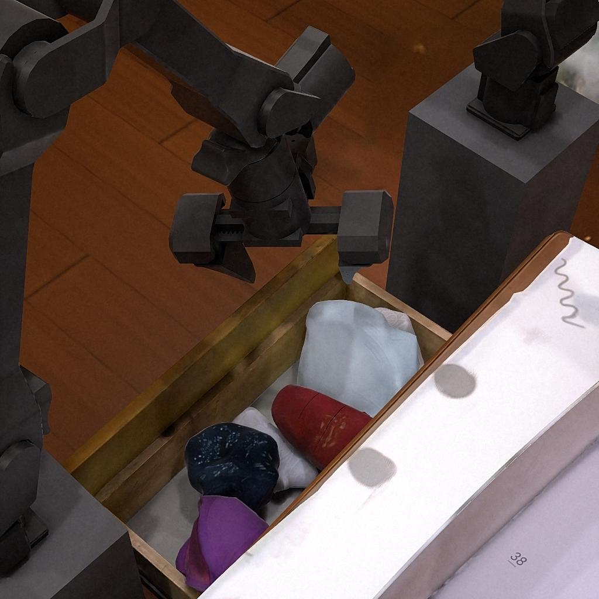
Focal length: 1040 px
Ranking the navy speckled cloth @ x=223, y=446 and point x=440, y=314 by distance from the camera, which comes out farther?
point x=440, y=314

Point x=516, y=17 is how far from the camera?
90.2 centimeters

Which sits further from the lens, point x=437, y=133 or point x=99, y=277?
point x=99, y=277

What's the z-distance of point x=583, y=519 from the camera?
74.5 centimeters

